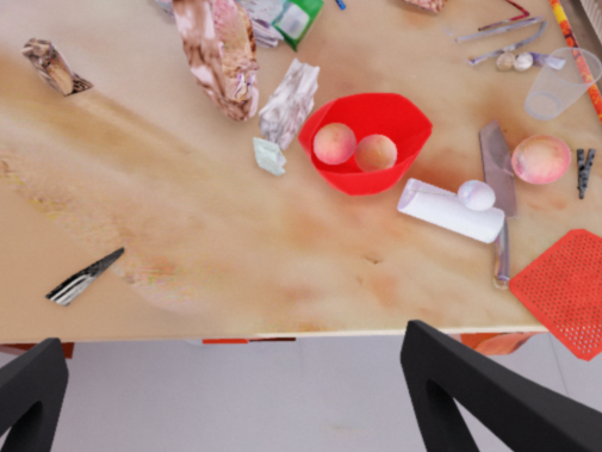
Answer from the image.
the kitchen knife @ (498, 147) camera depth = 72.5 centimetres.
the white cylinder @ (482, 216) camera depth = 62.7 centimetres.
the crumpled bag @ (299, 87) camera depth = 68.0 centimetres.
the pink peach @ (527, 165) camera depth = 66.2 centimetres.
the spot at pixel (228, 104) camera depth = 67.6 centimetres.
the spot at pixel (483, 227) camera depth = 62.8 centimetres.
